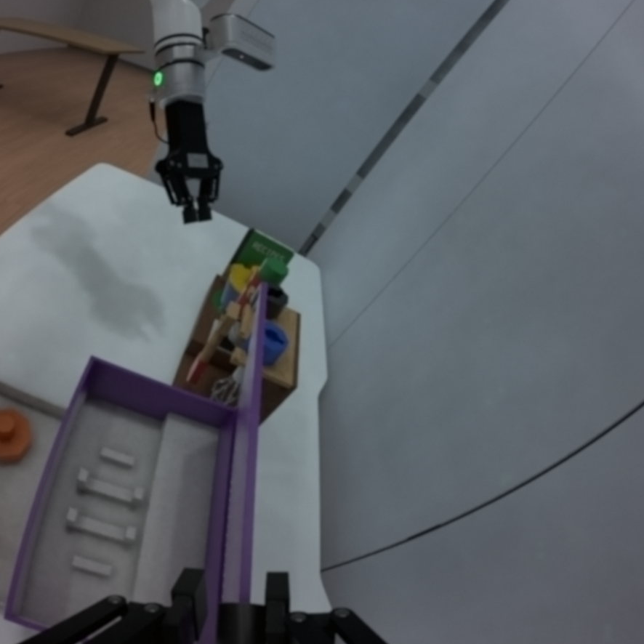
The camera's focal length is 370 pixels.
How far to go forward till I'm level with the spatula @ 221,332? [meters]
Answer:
That'd be 0.256 meters.
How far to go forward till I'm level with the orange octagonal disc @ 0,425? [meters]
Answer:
That'd be 0.166 meters.
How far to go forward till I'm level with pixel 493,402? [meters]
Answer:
That'd be 0.214 meters.
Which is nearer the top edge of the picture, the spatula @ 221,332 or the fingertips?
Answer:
The spatula @ 221,332 is closer to the top edge than the fingertips.
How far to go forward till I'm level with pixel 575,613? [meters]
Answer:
That'd be 0.071 meters.
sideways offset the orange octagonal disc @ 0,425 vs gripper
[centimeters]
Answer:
24.2 centimeters to the left or so.
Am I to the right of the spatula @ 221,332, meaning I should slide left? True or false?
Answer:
True
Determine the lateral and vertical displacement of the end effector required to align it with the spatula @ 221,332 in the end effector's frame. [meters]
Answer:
The gripper should go 0.045 meters to the left and 0.130 meters up.
